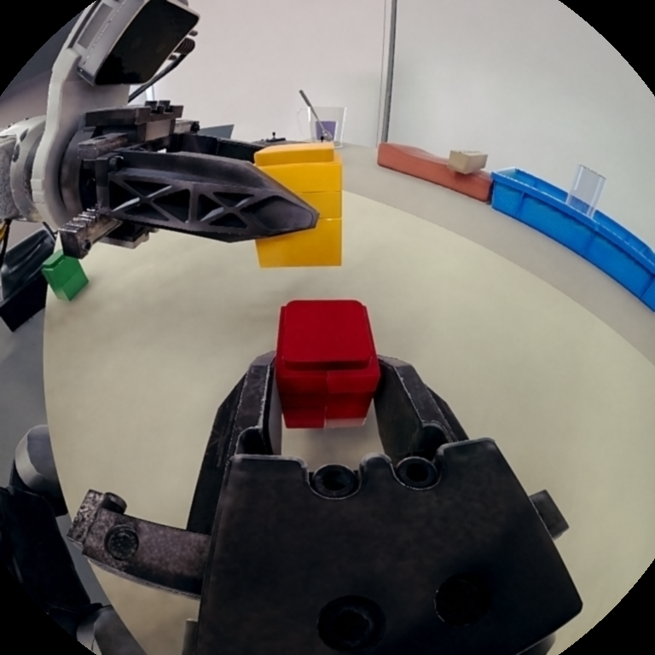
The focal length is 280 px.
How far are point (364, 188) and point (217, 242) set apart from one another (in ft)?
0.771

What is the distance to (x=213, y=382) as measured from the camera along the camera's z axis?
5.47 inches

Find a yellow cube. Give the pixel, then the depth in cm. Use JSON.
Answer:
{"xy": [312, 246], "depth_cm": 9.6}

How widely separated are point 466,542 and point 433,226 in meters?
0.319

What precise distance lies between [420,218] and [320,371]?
28.4cm

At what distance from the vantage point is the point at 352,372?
0.267 ft

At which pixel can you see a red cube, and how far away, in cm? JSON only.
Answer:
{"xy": [332, 380], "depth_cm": 8.1}

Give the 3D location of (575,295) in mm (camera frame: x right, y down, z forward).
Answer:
(267, -34, 212)

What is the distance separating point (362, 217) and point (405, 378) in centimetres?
25.8

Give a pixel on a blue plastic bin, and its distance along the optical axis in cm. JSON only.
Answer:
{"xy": [528, 189], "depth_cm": 28.7}

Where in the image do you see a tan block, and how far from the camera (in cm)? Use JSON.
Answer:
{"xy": [464, 159], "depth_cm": 33.0}

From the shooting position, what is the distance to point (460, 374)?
0.146 meters

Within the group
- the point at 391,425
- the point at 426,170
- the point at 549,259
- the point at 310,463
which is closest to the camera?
the point at 391,425

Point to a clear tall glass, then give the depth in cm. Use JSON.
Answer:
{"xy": [582, 186], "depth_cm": 27.9}

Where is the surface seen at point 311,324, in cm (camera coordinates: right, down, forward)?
(-0.5, -0.1, 8.8)

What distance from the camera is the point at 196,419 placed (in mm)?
123

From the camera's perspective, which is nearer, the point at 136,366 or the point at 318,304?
the point at 318,304

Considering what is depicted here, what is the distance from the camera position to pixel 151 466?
0.102 meters

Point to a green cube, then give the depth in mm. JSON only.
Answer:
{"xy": [72, 275], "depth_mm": 182}

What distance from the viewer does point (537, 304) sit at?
0.196m

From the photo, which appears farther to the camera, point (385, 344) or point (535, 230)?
point (535, 230)

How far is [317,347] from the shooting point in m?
0.081

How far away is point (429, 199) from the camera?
35.1cm
